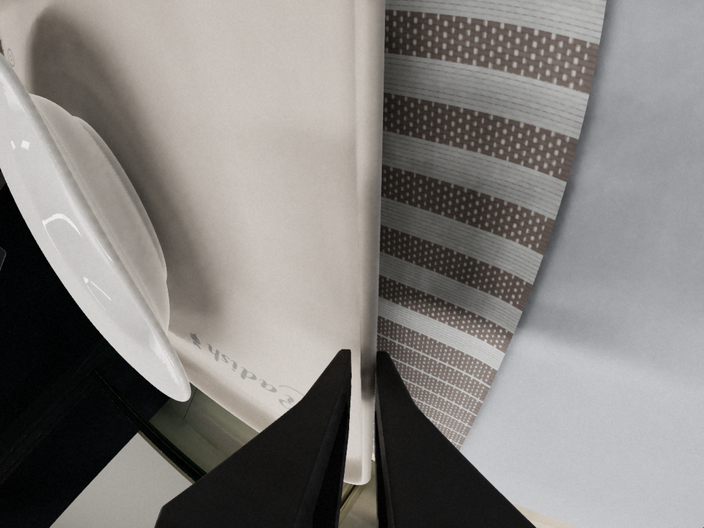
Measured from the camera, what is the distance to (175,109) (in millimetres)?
104

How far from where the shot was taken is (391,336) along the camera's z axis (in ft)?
0.536

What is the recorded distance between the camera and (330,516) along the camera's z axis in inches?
3.37

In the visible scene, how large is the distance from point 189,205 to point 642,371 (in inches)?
6.53

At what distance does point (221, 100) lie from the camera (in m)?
0.091

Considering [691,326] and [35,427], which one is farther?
[35,427]

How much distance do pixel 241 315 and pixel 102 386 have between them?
1246 millimetres

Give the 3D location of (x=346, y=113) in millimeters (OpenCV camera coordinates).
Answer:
(-1, -29, 74)

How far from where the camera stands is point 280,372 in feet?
0.576

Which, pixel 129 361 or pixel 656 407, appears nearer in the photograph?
pixel 656 407

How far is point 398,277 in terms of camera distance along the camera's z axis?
14.0 cm

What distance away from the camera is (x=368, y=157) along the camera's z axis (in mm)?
62

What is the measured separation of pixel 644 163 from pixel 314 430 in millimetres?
93

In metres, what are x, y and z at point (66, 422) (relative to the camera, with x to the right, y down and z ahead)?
(-1.152, 0.633, 1.221)

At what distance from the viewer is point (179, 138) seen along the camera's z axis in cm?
11.1

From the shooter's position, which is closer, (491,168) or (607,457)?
(491,168)

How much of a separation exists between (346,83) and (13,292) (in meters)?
1.577
